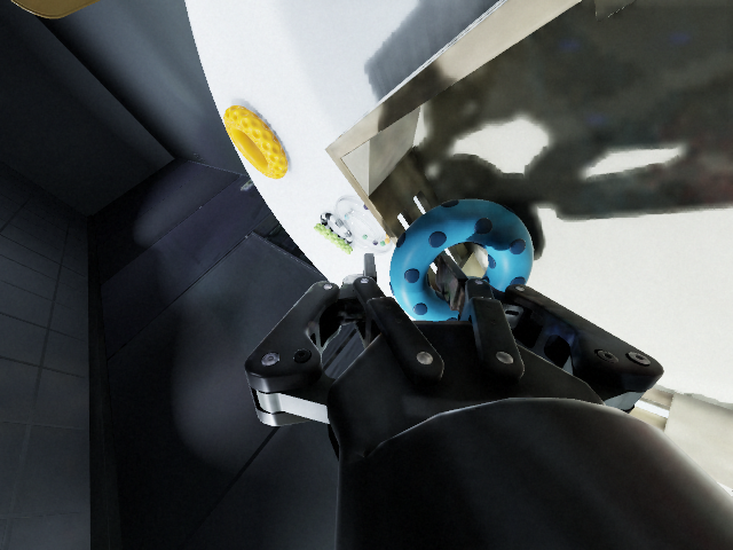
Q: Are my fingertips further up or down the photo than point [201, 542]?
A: up
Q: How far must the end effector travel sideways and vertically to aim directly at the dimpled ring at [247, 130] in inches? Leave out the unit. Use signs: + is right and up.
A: [-5.9, 3.5]
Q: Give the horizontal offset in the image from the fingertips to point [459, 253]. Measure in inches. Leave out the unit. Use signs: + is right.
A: 2.2
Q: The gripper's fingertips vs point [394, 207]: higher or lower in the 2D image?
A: lower
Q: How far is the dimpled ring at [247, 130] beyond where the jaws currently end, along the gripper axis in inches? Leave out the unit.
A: 6.0
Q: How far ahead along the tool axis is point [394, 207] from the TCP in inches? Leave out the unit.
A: 0.6
